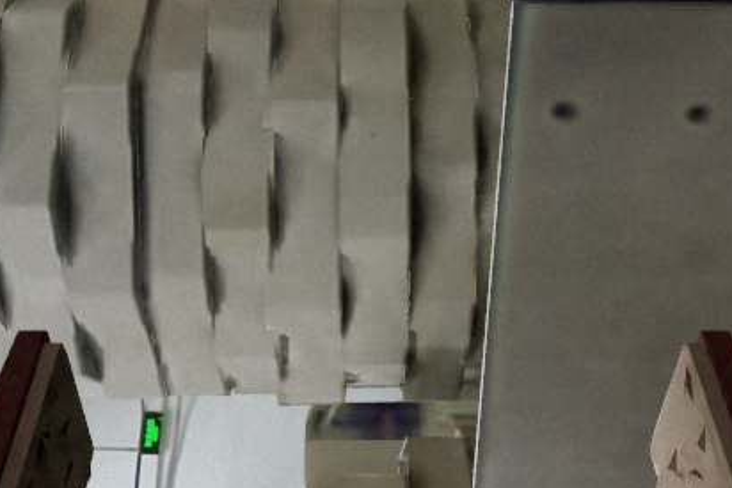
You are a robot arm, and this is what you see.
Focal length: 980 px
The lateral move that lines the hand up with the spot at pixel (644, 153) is 4.7 centimeters right.
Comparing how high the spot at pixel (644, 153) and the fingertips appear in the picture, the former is higher.
